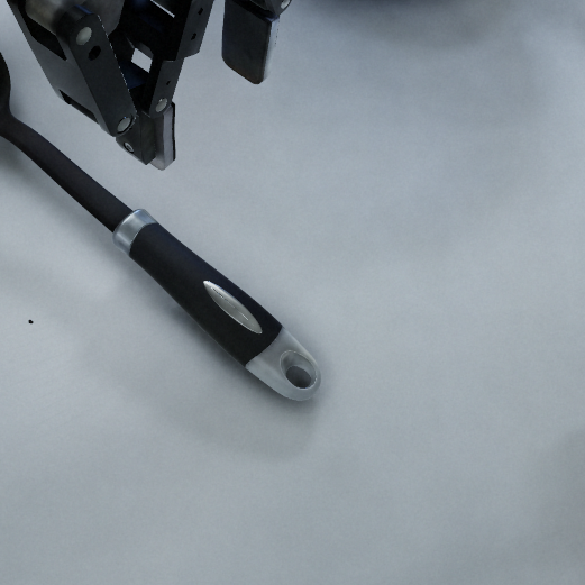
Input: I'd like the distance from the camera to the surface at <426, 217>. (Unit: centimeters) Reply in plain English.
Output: Its depth is about 49cm.
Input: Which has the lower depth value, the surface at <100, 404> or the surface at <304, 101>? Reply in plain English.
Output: I'd say the surface at <100, 404>.
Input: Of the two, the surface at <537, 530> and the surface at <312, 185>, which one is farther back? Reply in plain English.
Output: The surface at <312, 185> sits farther back.
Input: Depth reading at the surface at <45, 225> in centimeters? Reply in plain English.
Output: Roughly 45cm from the viewpoint.
